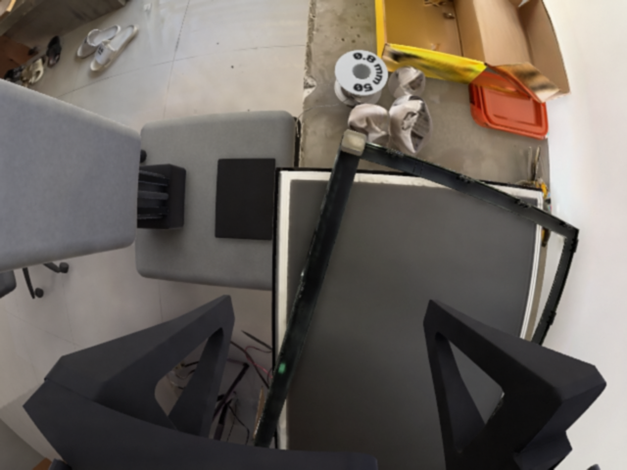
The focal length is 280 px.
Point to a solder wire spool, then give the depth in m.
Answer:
(355, 88), 0.256 m

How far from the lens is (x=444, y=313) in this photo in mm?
94

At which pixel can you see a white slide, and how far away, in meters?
[107,34], 0.830 meters

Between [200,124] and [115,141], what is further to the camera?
[200,124]

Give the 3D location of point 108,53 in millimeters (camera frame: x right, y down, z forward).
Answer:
(-875, -775, 812)

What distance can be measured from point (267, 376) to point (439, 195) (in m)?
0.864

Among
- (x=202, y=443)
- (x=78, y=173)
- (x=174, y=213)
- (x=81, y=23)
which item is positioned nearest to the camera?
(x=202, y=443)

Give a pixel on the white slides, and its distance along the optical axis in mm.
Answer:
(127, 34), 823 mm

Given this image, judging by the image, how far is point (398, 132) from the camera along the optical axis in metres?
0.266

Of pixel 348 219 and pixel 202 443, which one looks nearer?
pixel 202 443

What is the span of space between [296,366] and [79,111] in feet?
1.175

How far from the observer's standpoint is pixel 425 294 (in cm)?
25.7

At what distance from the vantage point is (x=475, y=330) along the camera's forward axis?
2.85 inches

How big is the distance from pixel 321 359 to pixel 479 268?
0.605 feet

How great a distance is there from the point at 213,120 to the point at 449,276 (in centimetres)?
66.6

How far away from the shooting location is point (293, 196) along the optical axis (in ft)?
0.855

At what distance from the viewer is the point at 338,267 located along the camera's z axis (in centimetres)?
26.2

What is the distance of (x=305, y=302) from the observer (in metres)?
0.264

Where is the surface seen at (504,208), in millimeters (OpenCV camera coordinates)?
(192, -27, 241)

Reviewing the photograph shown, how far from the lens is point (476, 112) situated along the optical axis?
11.28 inches

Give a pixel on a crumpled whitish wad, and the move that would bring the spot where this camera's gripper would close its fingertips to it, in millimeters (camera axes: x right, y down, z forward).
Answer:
[413,114], offset (92, -151, 137)
